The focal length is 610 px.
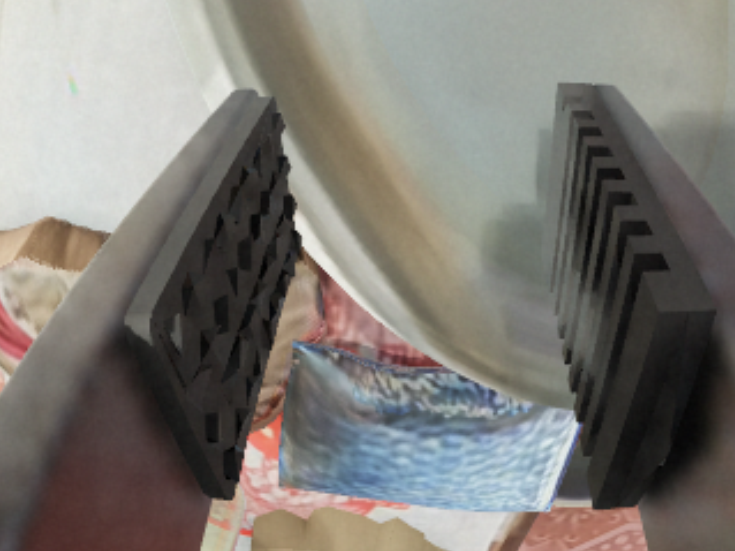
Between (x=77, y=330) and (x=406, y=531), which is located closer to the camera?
(x=77, y=330)

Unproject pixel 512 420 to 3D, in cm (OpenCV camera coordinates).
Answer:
(5.7, 5.9, 23.4)

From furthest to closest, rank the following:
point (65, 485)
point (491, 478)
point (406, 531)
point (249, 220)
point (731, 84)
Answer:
point (406, 531) → point (491, 478) → point (731, 84) → point (249, 220) → point (65, 485)

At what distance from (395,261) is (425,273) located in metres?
0.013

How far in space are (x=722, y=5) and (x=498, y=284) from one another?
0.452 feet

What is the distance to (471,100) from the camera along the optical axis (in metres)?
0.204

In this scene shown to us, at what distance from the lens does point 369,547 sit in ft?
0.992

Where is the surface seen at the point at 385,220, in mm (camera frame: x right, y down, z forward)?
(6, -20, 215)

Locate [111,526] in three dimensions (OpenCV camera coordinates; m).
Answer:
(-0.017, 0.016, 0.035)

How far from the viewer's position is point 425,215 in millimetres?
224

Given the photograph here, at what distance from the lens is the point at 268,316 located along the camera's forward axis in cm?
6.6

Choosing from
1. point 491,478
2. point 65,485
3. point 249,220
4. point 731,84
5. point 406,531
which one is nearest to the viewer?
point 65,485

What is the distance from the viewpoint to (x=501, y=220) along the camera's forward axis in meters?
0.223

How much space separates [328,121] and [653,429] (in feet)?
0.599

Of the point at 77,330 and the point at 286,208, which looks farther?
the point at 286,208

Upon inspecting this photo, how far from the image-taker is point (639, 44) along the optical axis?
7.42 inches

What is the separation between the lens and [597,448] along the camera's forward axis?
0.048m

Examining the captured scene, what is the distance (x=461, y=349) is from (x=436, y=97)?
0.089 m

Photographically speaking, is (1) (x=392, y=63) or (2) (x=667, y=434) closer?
(2) (x=667, y=434)

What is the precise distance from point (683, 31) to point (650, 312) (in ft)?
0.649

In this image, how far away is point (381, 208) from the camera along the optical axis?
0.215 metres

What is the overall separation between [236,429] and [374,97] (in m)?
0.171

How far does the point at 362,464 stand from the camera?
251mm
